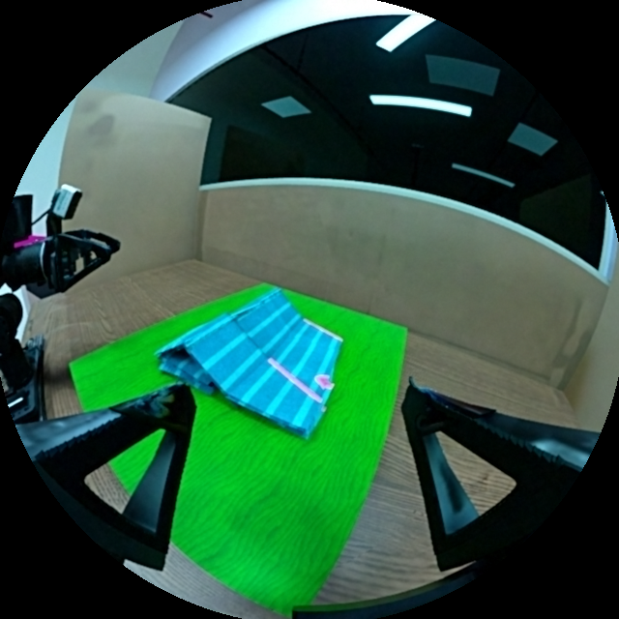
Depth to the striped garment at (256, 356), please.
0.239 m.

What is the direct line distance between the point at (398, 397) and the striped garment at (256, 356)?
0.252 m.

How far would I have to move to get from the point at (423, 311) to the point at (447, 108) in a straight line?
0.648 m.

